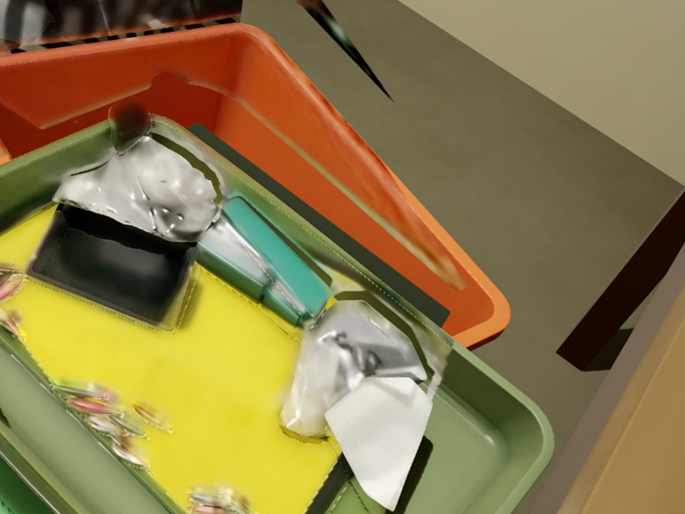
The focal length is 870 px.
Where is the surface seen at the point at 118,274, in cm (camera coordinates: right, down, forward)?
(-15.1, 1.1, 58.5)

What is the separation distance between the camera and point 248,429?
53.9 centimetres

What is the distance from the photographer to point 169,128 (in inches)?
24.87

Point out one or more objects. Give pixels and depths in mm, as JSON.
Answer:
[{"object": "lure", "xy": [9, 321], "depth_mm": 536}, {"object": "crumpled grey bag", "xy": [136, 188], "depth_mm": 594}, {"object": "teal stapler", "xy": [245, 237], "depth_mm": 601}]

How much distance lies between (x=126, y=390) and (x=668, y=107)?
1.027 metres

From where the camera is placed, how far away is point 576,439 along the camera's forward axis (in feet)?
1.663

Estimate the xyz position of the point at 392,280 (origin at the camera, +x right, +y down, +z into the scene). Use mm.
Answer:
(38, 18, 657)

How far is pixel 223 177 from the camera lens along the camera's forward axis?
62.8 centimetres

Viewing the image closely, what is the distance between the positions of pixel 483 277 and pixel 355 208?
0.145m

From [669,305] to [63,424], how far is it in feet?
1.217

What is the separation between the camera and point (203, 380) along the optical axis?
552 millimetres

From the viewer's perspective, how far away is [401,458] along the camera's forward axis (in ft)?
1.711

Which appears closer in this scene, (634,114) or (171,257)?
(171,257)

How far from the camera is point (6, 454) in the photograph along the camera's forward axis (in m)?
0.441

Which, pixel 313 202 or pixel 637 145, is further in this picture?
pixel 637 145

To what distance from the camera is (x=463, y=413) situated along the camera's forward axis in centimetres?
60.0

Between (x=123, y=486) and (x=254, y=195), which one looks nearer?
(x=123, y=486)

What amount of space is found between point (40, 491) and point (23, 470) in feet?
0.047
